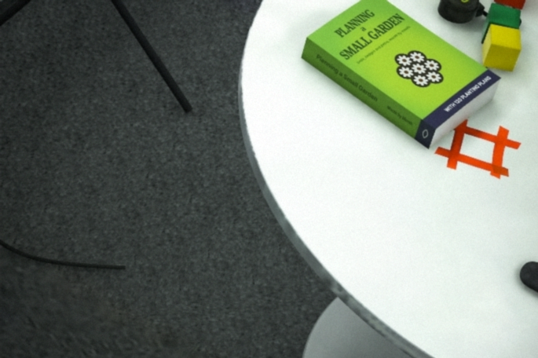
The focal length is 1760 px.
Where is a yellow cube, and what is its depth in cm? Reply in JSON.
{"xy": [494, 51], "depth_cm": 279.6}
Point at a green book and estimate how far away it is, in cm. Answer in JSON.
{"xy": [452, 82], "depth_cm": 270.8}
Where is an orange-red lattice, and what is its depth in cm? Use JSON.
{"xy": [459, 129], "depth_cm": 270.4}
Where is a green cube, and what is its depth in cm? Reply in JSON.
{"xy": [504, 16], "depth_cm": 284.0}
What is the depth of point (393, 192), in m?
2.579
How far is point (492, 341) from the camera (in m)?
2.418
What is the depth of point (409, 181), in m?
2.602
